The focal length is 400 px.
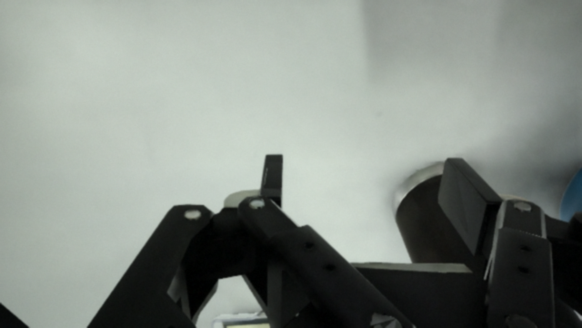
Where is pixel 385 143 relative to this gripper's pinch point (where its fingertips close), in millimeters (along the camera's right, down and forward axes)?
(38, -18, 116)

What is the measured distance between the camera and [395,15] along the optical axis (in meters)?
0.233

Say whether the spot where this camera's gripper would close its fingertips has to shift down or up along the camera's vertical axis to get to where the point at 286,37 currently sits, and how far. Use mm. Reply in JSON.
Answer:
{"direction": "up", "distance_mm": 77}

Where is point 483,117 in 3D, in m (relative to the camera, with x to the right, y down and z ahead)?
(0.135, -0.032, 0.283)

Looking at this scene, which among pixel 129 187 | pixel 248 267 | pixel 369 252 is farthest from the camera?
pixel 369 252

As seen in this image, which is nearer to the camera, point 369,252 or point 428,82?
point 428,82

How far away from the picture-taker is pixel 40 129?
25.9 centimetres

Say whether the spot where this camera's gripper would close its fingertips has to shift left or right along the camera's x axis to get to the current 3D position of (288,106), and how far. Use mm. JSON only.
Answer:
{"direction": "left", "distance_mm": 31}

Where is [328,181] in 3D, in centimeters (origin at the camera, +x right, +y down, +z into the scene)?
(2.9, 1.4, 30.7)

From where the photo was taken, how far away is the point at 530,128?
29.2 centimetres

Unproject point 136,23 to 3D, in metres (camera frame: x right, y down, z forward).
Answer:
(-0.085, -0.078, 0.223)

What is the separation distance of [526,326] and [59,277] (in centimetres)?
37.2

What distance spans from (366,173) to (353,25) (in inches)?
4.50

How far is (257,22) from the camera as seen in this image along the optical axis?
0.751 feet

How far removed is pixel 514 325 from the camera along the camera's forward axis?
0.245 ft

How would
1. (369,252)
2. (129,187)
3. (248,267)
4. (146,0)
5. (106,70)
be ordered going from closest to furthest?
(248,267) < (146,0) < (106,70) < (129,187) < (369,252)

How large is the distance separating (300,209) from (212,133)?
9.7 cm

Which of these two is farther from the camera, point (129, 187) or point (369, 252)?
point (369, 252)

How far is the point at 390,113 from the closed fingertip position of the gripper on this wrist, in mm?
114

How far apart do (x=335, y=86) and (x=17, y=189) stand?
23.4 centimetres

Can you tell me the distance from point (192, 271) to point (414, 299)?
6.3cm

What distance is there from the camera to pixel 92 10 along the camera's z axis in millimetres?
217

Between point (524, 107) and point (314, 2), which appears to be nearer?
point (314, 2)

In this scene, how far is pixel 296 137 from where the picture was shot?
0.279m

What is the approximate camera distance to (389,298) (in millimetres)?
90

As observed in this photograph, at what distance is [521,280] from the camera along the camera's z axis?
0.087m

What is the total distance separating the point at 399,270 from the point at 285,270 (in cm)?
2.9
